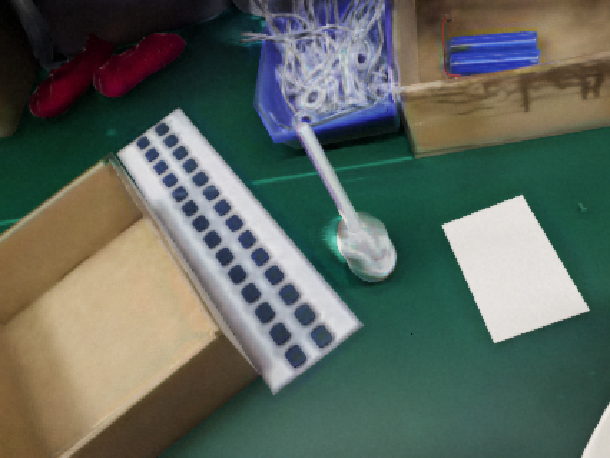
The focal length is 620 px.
The estimated width of the white paper card seen at (506, 269) is 6.1 centimeters.
From the lens, the empty cardboard box seen at (56, 308) is about 53.0 centimeters away.
The whitish brush seen at (355, 228) sits 40.4 centimeters from the camera.
